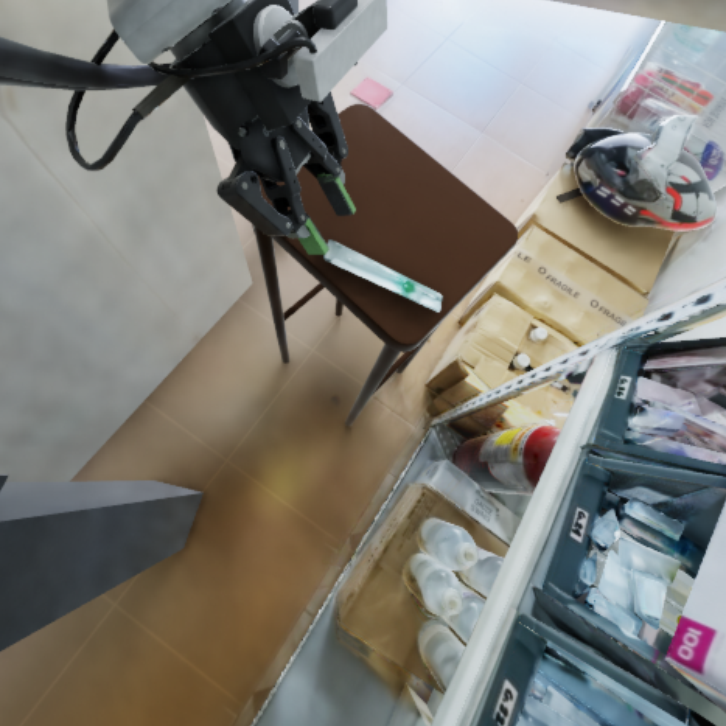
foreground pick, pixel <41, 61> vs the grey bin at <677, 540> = pixel <41, 61>
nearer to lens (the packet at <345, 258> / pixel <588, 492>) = pixel <588, 492>
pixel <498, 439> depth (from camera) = 0.810 meters
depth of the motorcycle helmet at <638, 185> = 0.934 meters
